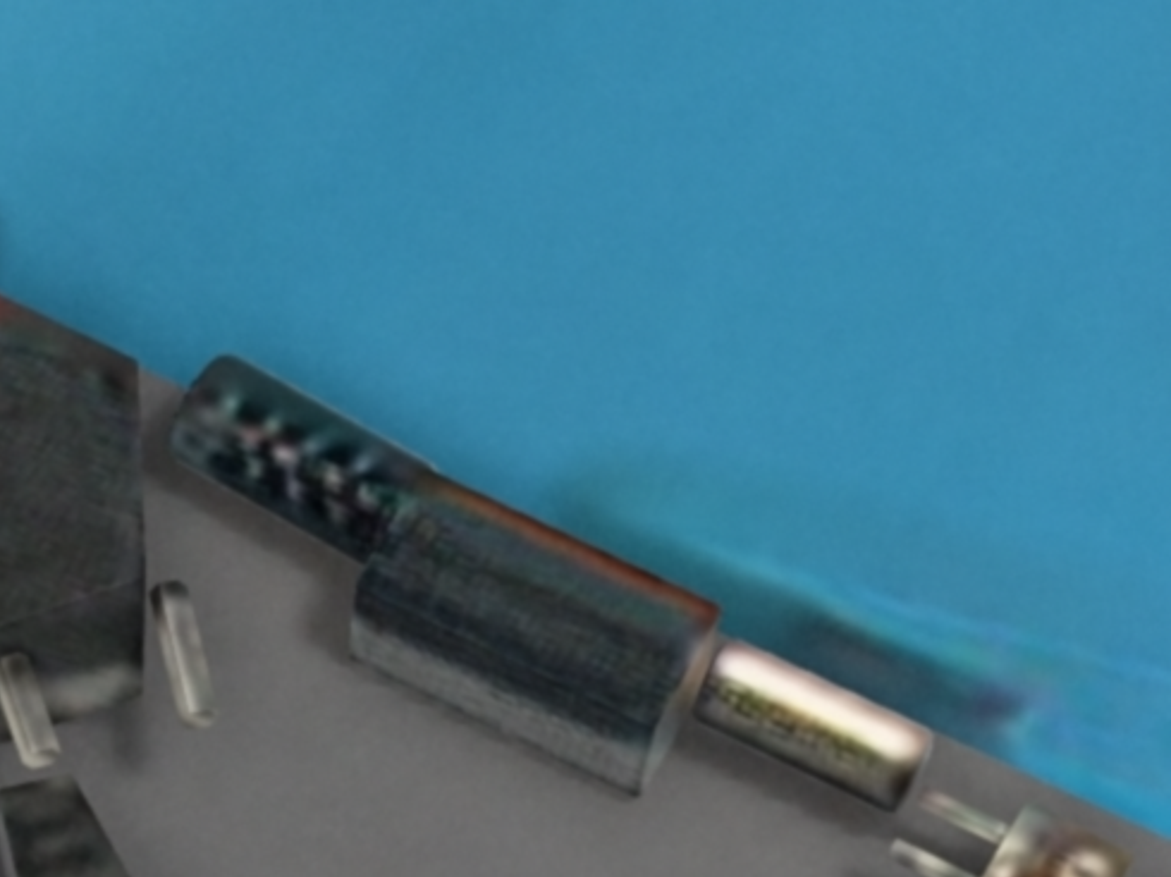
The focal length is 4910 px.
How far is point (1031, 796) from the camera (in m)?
0.298
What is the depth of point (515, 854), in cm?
29.6
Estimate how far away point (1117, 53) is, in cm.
32.9
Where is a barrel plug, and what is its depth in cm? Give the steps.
Location: (524, 586)
Edges: (168, 442), (887, 814)
Size in the image = sqrt((887 - 168)^2 + (814 - 442)^2) = 810 px
Real size ≈ 4.9 cm
Depth = focal length * real size / size in the image = 4910 * 4.9 / 810 = 29.7 cm
